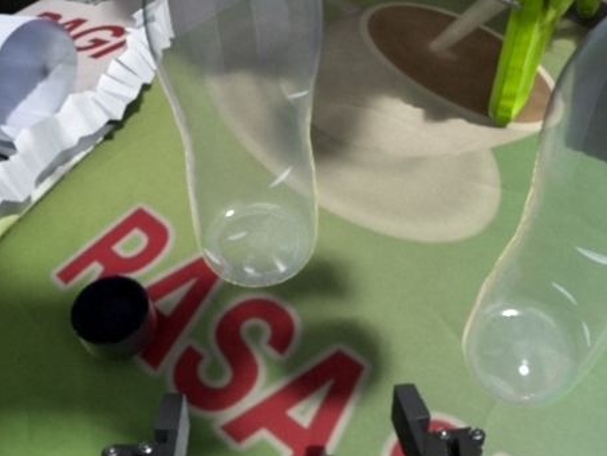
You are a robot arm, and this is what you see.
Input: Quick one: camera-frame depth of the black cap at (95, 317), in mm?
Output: 263mm
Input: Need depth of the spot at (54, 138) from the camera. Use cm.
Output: 31.1cm
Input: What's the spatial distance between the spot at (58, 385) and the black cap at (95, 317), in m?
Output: 0.041m
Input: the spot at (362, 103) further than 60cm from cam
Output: no
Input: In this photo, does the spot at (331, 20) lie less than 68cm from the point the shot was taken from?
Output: yes
